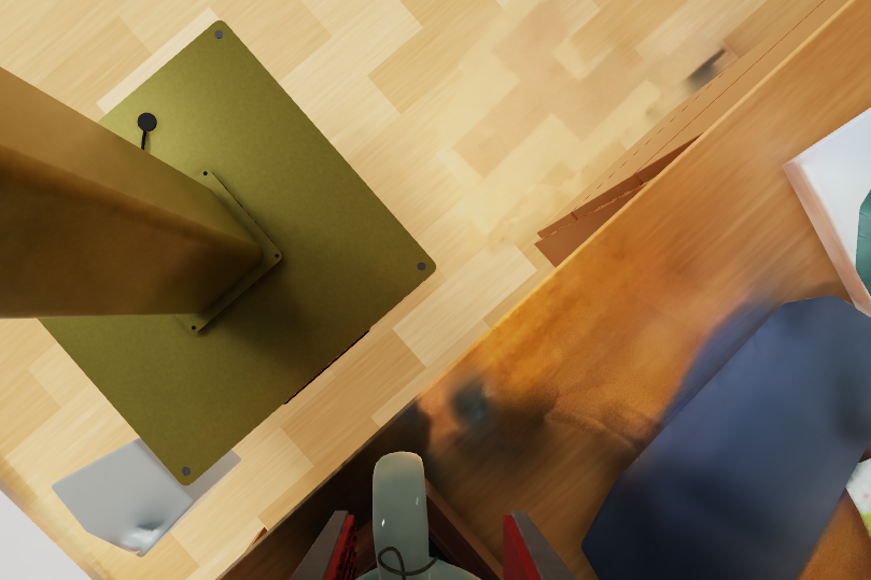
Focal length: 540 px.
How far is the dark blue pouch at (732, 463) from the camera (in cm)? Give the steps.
Physical size ≈ 10.8 cm
Edges: (666, 426), (828, 517)
Size in pixels = √((828 − 666)² + (517 − 426)²) = 186 px
Depth = focal length × physical size ÷ size in pixels = 540 × 10.8 ÷ 186 = 31.4 cm
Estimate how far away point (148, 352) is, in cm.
79.5
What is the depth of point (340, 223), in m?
0.801
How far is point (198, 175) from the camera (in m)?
0.788
